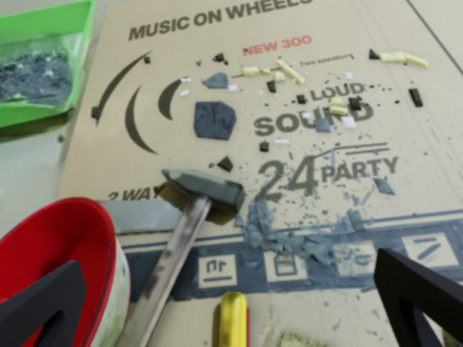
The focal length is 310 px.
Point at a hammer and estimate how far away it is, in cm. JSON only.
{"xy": [149, 303], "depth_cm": 33.9}
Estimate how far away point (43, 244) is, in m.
0.388
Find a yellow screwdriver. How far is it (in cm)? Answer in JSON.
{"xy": [231, 330], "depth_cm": 31.2}
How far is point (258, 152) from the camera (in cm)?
45.9
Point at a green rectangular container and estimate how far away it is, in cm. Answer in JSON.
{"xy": [31, 44], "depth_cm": 80.3}
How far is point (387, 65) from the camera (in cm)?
50.5
